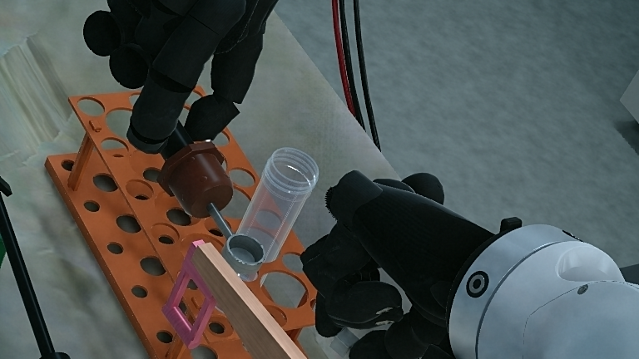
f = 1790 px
What's the camera's distance to the spot at (108, 313) (centimeters)? -> 107.5
So how far is the clear test tube at (279, 213) from the laboratory apparatus at (45, 350) (centimeters)? -> 31.6
Between the spot at (616, 331) and the spoon at (207, 198), what's the distance (centimeters)? -> 28.6
Is the distance from the camera to the spoon at (207, 198) smaller than the distance from the camera to the laboratory apparatus at (45, 350)? Reply YES or NO. -> NO
